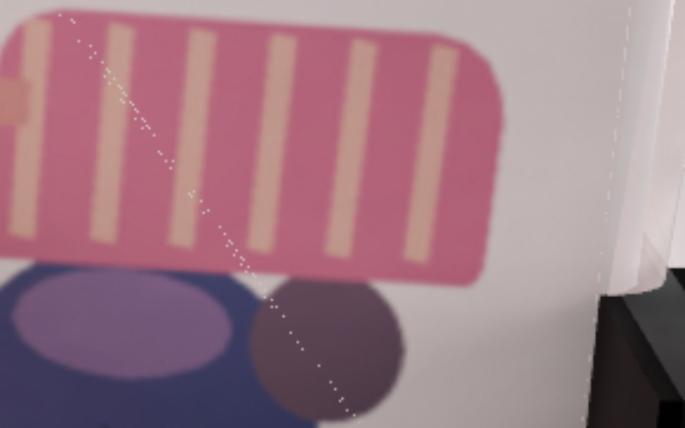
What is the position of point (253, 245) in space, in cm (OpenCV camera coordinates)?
(-0.7, 0.2, 13.2)

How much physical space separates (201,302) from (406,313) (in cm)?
1.5

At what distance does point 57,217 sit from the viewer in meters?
0.13

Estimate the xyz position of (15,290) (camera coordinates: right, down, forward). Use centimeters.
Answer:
(-2.4, 0.6, 13.2)

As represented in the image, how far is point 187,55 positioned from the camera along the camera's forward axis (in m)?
0.13

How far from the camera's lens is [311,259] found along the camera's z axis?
0.438ft

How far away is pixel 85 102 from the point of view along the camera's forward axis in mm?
127

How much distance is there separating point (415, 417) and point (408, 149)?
2.2cm

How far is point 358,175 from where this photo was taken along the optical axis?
131 millimetres

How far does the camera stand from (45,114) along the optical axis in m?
0.13

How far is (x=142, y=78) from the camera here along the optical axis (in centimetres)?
12.7

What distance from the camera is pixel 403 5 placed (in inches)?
4.99

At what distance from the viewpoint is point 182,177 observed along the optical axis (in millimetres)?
130

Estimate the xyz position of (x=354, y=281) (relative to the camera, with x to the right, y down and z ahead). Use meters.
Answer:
(0.001, 0.005, 0.134)

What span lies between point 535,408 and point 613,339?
0.01 meters

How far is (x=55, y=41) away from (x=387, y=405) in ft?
0.12
